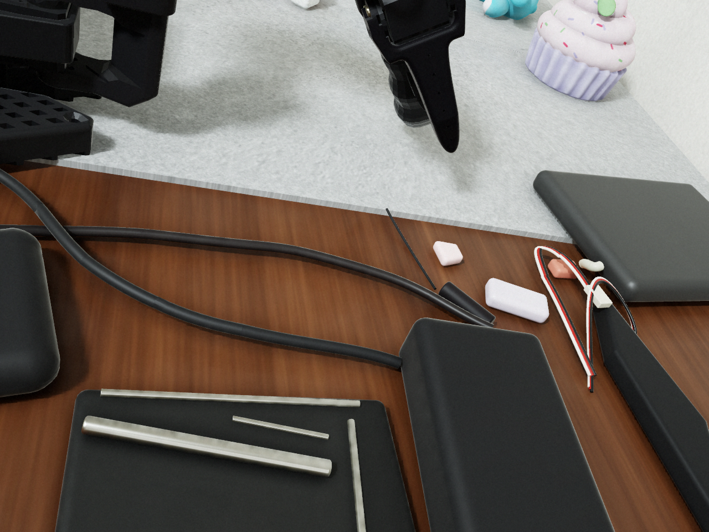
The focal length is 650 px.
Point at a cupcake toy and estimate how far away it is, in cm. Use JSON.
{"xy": [570, 57], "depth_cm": 57.6}
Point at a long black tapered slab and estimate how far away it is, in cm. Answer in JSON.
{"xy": [674, 424], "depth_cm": 29.7}
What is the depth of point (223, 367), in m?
0.260
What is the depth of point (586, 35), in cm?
56.8
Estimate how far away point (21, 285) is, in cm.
23.3
